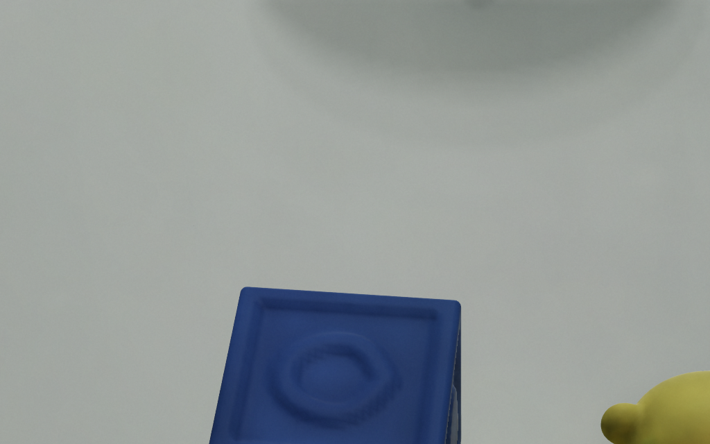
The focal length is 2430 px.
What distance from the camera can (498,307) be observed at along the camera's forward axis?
0.737m

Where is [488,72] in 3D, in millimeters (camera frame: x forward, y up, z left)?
(811, 50, -44)

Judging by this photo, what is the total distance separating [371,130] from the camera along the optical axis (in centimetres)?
79.3

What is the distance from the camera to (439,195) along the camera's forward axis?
0.771m

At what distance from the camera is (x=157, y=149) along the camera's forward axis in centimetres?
79.0

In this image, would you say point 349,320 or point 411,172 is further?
point 411,172

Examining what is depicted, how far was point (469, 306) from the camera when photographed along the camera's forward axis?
0.737 m

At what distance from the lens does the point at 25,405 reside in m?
0.716

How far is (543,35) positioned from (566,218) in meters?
0.087

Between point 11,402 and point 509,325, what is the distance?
0.150m

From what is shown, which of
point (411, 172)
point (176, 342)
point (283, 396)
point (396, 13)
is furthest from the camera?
point (396, 13)

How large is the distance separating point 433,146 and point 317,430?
0.768 feet

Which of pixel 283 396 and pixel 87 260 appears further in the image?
pixel 87 260

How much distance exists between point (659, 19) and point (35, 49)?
0.212m

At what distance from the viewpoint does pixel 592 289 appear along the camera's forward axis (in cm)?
74.1

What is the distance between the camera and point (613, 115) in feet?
2.607

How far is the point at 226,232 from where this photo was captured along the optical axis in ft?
2.503

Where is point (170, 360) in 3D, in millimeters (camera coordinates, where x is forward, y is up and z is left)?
(726, -41, 55)

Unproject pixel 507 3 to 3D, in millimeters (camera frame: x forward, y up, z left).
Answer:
(836, 75, -52)

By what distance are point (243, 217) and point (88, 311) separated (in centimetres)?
6.0

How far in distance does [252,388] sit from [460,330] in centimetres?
5.5

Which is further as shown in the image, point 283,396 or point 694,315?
point 694,315

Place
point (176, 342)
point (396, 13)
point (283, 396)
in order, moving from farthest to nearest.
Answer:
point (396, 13) > point (176, 342) > point (283, 396)
